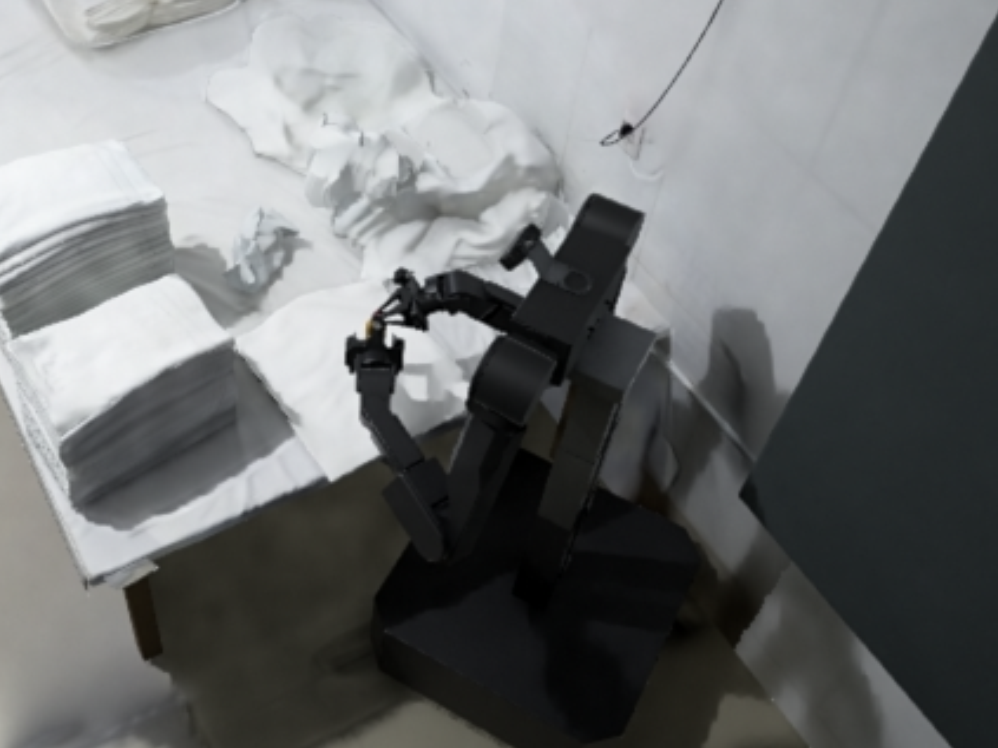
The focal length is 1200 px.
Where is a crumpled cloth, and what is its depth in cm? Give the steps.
Position in the image: (267, 248)
Edges: (238, 287), (278, 212)
Apparent span = √((278 − 238)² + (287 − 212)²) = 85 px
True span ≈ 19.3 cm
Distance = focal length × true span / apparent span = 1200 × 19.3 / 85 = 272.5 cm
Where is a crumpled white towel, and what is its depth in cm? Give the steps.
Position in the image: (364, 163)
Edges: (307, 147), (392, 195)
Apparent span = √((392 − 307)² + (195 − 147)²) = 98 px
True span ≈ 22.0 cm
Distance = focal length × true span / apparent span = 1200 × 22.0 / 98 = 269.4 cm
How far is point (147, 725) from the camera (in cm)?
274.3
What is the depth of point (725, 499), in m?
2.710
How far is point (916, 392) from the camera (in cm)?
179.0
